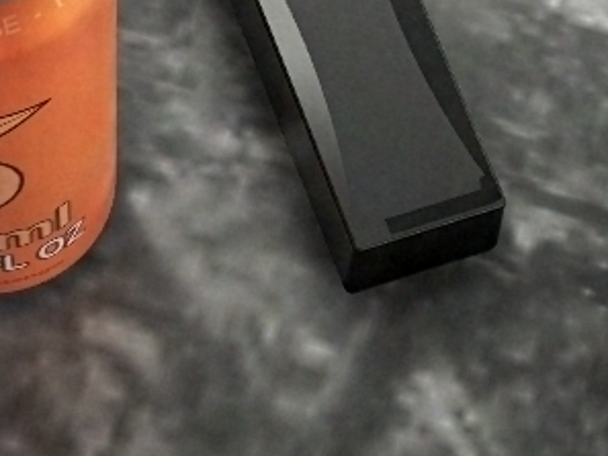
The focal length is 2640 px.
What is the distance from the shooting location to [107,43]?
0.61m

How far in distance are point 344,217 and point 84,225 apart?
0.07 meters

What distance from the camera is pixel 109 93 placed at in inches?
25.00

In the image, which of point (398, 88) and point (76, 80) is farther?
point (398, 88)

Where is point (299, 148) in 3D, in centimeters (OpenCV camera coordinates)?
(-0.1, -2.1, 70.6)

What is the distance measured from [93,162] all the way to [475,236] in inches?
4.32

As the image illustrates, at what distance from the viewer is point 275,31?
703 millimetres

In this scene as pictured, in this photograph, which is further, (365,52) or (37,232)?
(365,52)

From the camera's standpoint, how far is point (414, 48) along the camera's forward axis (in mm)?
705

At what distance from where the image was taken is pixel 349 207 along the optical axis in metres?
0.69

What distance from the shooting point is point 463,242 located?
0.70 meters

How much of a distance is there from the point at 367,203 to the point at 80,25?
0.429 feet

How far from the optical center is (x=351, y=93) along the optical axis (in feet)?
2.29

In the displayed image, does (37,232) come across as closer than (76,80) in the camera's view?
No

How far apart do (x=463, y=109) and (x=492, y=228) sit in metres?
0.03

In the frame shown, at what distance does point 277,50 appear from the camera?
27.59 inches

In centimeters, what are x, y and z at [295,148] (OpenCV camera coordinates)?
(-0.2, -2.1, 71.0)
